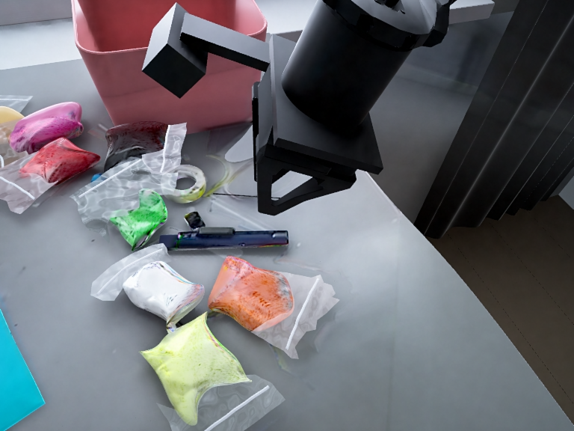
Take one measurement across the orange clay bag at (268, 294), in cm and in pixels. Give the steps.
True span ~ 8.9 cm
Edge pixels: (222, 266), (316, 323)
Apparent span = sqrt((316 - 222)**2 + (323 - 266)**2) = 110 px
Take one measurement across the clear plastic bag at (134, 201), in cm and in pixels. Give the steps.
True span ~ 9.1 cm
Edge pixels: (91, 231), (177, 172)
Apparent span = sqrt((177 - 91)**2 + (231 - 172)**2) = 104 px
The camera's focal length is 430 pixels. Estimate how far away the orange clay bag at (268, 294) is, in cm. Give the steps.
Depth = focal length * true span / apparent span = 430 * 8.9 / 110 = 34.8 cm
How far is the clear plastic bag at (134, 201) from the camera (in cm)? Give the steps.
Depth = focal length * true span / apparent span = 430 * 9.1 / 104 = 37.6 cm
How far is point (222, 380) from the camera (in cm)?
28.5
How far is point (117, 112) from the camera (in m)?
0.409
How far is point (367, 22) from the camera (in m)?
0.203
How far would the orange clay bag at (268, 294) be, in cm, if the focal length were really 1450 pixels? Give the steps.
Depth = focal length * true span / apparent span = 1450 * 8.9 / 110 = 117.3 cm
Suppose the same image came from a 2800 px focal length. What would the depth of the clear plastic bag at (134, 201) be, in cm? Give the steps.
Depth = focal length * true span / apparent span = 2800 * 9.1 / 104 = 245.0 cm
